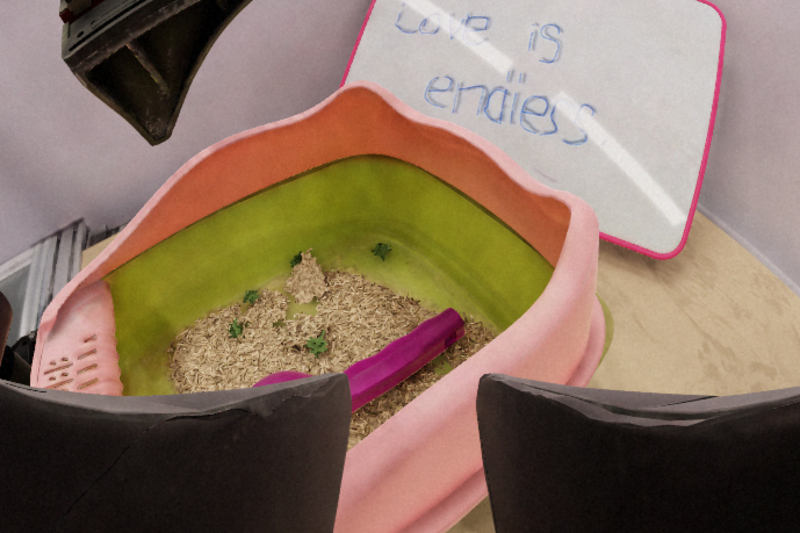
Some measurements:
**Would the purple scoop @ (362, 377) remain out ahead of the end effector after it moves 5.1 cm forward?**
yes

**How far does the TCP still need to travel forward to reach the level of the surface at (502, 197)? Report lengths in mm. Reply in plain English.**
The surface at (502, 197) lies ahead of the gripper tips, along the gripper axis, by 188 mm.

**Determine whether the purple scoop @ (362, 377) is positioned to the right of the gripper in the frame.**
no

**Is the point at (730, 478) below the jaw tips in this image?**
Yes.

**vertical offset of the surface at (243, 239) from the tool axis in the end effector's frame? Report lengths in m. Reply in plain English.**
For the arm to point straight at the surface at (243, 239), its up/down shift in gripper coordinates is 0.088 m down.

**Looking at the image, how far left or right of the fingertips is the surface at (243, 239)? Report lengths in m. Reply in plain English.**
The off-center distance of the surface at (243, 239) from the gripper centerline is 0.149 m to the left.

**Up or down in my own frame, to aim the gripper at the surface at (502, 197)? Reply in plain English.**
In gripper coordinates, pointing straight at the surface at (502, 197) requires the gripper to move down.

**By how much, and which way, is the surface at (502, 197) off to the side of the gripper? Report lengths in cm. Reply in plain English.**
To be in line with the surface at (502, 197), the fingertips should slide 5.8 cm to the right.

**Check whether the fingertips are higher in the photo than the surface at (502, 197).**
No.

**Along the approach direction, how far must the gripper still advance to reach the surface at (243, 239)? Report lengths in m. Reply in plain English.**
Projected onto the approach axis, the distance from the fingertips to the surface at (243, 239) comes to 0.231 m.

